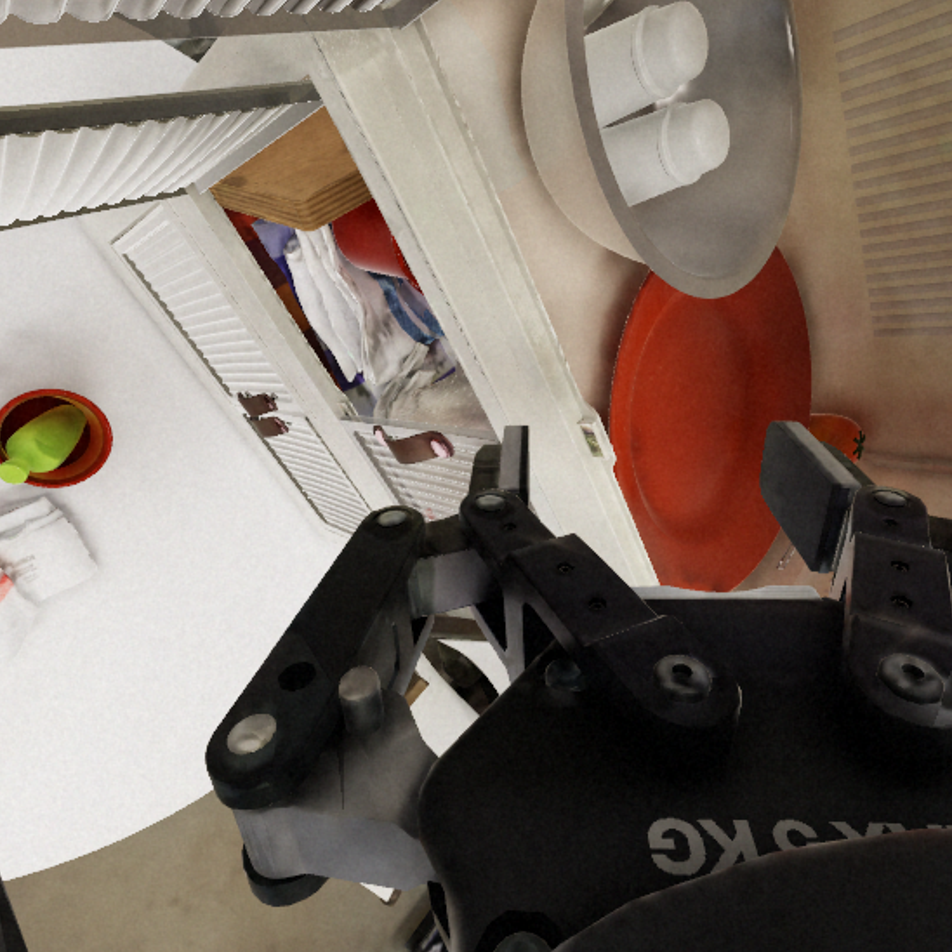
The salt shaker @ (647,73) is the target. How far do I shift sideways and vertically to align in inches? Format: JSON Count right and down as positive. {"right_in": 1.0, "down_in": -4.2}
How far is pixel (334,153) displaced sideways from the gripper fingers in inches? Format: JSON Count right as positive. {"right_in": -6.2}
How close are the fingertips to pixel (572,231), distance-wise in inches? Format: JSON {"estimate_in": 8.5}
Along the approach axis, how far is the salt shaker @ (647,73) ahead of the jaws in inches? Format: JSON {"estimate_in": 7.3}
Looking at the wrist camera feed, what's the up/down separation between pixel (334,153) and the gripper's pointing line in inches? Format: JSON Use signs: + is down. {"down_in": -2.9}
